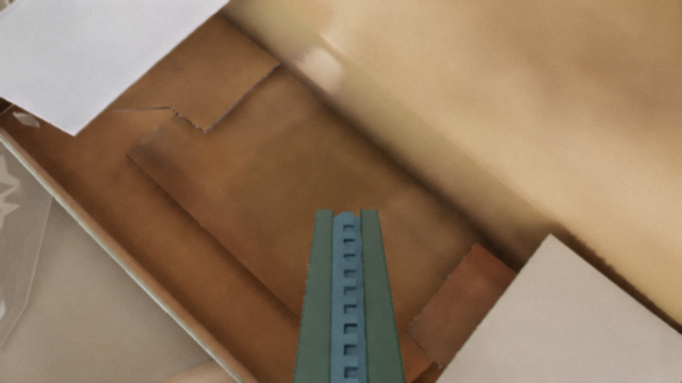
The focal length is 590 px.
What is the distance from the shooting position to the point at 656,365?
0.152 m

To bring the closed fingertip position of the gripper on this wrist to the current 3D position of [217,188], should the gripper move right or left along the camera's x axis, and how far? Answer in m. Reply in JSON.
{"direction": "left", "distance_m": 0.044}

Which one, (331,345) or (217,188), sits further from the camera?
(217,188)

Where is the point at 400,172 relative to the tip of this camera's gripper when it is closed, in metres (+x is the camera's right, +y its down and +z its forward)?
(0.020, -0.020, 0.091)

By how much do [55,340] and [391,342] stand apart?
0.155 m

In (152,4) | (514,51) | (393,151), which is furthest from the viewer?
(393,151)

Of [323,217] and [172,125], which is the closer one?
[323,217]

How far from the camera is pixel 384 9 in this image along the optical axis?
0.162 meters

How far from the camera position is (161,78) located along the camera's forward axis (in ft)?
0.715

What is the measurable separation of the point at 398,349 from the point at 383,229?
116 millimetres

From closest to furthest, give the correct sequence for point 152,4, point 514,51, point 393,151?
point 514,51, point 152,4, point 393,151

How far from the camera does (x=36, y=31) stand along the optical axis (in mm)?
181

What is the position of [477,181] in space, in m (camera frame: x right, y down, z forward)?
(0.042, -0.003, 0.179)

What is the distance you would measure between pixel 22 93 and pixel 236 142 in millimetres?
69

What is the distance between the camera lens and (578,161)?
0.149 m

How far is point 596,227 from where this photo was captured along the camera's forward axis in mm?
156

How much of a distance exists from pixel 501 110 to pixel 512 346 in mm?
61

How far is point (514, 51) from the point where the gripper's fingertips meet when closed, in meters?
0.067

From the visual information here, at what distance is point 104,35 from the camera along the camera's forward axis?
0.597 ft

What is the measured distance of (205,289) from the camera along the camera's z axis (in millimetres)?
194

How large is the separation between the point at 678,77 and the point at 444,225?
0.097 m

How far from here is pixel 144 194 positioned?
0.666ft

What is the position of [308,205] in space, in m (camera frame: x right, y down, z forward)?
(-0.011, 0.005, 0.204)

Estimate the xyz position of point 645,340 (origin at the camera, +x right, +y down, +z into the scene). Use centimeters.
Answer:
(7.9, 3.9, 15.3)

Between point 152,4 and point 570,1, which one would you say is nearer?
point 570,1

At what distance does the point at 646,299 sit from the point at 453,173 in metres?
0.065

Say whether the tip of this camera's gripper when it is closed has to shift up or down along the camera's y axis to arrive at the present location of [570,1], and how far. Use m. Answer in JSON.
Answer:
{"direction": "up", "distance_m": 0.055}
